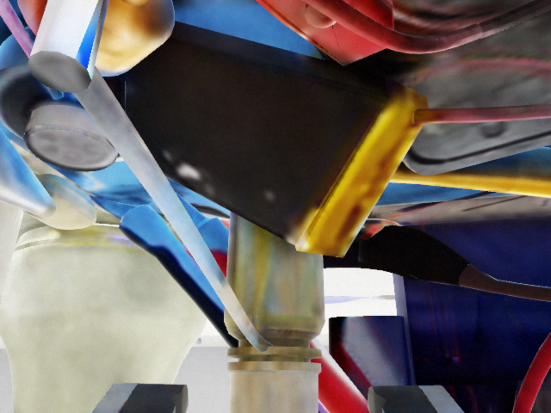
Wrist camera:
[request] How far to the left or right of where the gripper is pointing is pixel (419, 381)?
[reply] Right 4 cm
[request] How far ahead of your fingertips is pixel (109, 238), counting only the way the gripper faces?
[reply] Roughly 6 cm
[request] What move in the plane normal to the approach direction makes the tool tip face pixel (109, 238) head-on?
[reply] Left 6 cm and up 3 cm
